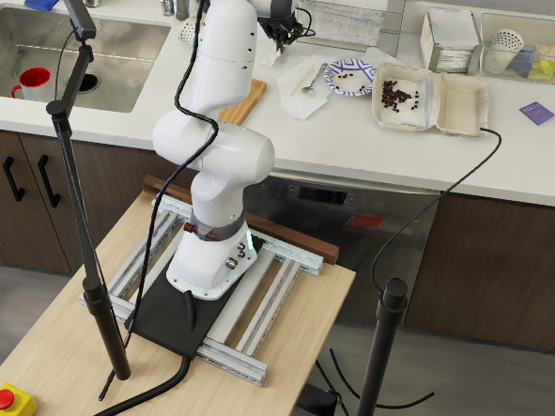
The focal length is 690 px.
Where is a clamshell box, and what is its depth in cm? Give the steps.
Location: (456, 95)
Opposite edges: (372, 93), (489, 108)
Size in pixels = sqrt((489 - 372)^2 + (108 - 93)^2) = 118 px
True size ≈ 31.9 cm
Depth = focal length * true size / size in pixels = 690 * 31.9 / 118 = 186.5 cm
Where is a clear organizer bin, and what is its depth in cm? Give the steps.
Location: (527, 66)
Opposite edges: (539, 83), (546, 18)
Size in pixels = sqrt((546 - 539)^2 + (83 - 18)^2) = 65 px
True size ≈ 19.6 cm
Depth = focal length * true size / size in pixels = 690 * 19.6 / 65 = 208.1 cm
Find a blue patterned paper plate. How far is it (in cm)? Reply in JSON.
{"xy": [348, 87], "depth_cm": 193.9}
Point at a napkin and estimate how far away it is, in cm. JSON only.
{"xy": [276, 62], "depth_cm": 201.0}
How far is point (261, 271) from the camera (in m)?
1.60
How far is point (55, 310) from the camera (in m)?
1.56
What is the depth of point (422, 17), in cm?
207.6
